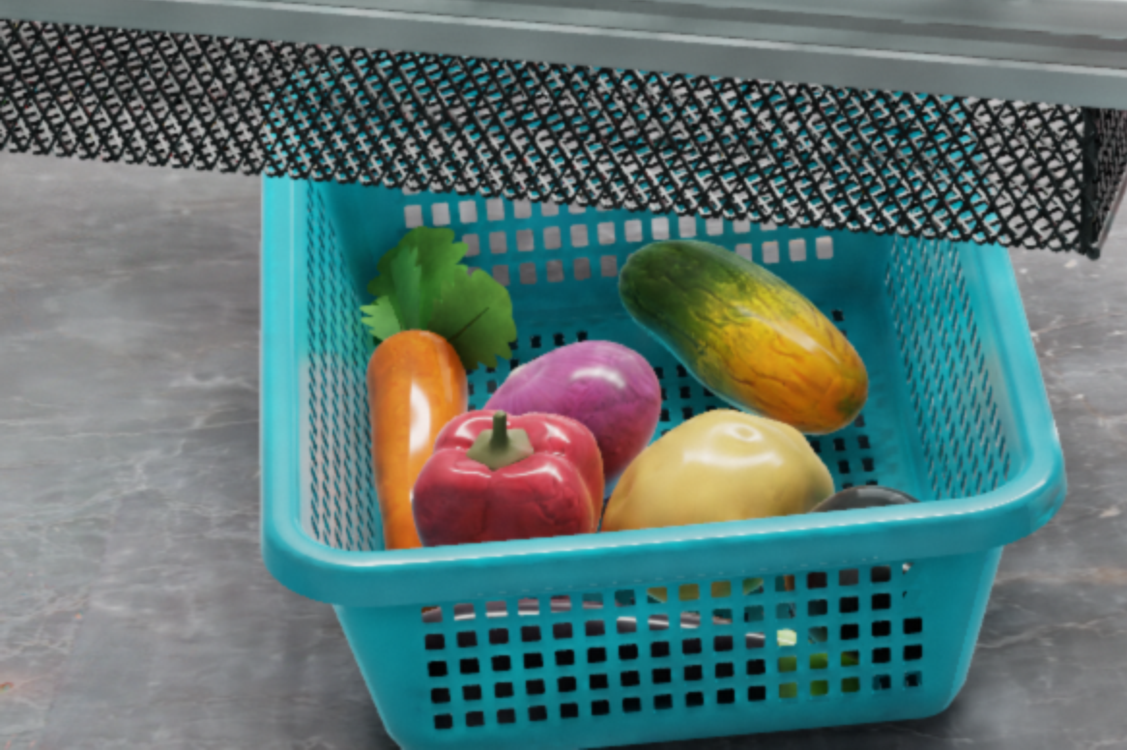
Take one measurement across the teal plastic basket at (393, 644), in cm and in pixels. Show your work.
Physical size: about 26.4 cm
Opposite edges: (261, 460), (1065, 460)
Apparent size = 1065 - 261 = 804 px
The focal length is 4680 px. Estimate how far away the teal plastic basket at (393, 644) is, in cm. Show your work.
Distance from the camera = focal length * physical size / apparent size = 4680 * 26.4 / 804 = 153.7 cm
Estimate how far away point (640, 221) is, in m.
1.803
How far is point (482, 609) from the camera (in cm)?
151.7
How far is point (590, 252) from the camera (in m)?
1.804
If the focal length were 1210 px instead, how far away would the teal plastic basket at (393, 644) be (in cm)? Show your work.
Distance from the camera = focal length * physical size / apparent size = 1210 * 26.4 / 804 = 39.7 cm
